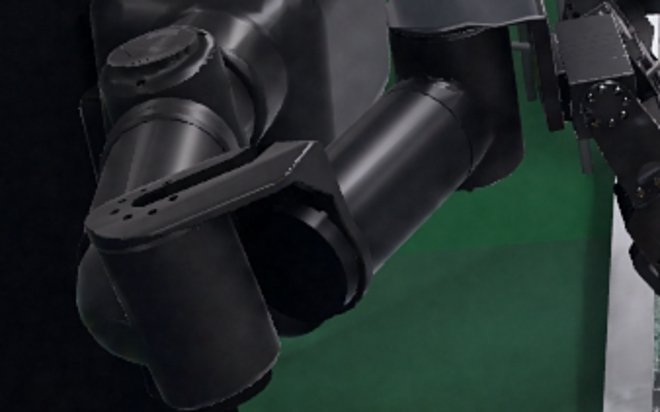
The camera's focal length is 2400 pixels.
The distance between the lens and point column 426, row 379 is 3.44m.
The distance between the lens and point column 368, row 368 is 3.51m.
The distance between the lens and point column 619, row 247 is 2.08m.
